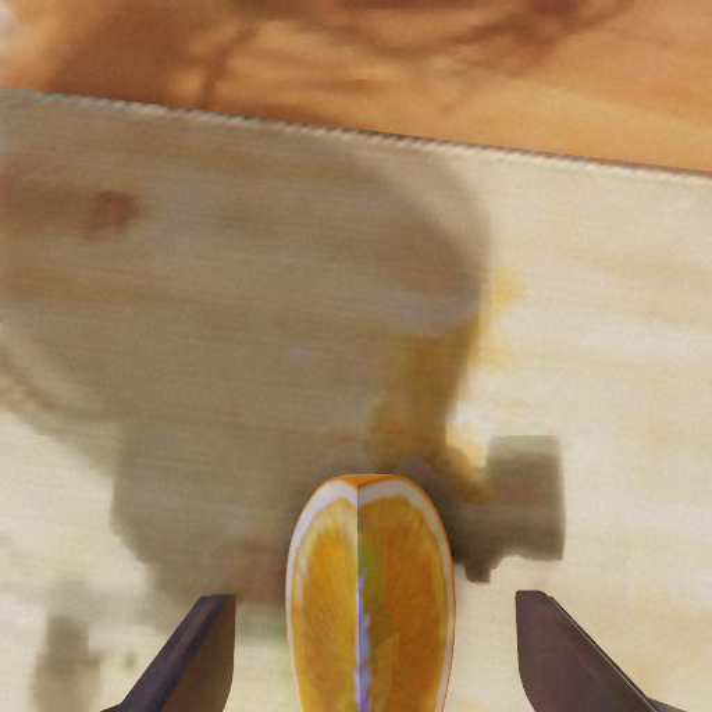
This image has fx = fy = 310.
depth of the point at <345, 541>
A: 6.9 cm
B: 2.1 cm
C: 3.8 cm
Answer: A
Tell me the distance from the viewpoint to the orange wedge at pixel <370, 536>.
A: 6.8 cm
B: 4.6 cm
Answer: A
I'd like to know the distance between the orange wedge at pixel <370, 536> and the point at <345, 541>.
Answer: 0.6 cm
How far does the point at <576, 305> lie from the point of view of this shot?
A: 11.0 cm
B: 41.2 cm
C: 26.5 cm
D: 17.0 cm
Answer: A
